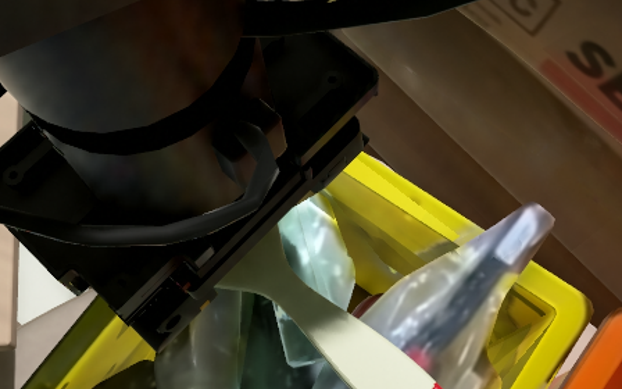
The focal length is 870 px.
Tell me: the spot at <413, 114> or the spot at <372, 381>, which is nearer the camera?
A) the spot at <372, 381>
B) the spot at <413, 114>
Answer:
A) the spot at <372, 381>
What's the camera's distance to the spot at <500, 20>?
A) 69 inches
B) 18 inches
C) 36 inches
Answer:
B) 18 inches
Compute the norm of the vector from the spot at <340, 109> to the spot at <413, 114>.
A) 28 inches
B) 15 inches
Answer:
B) 15 inches
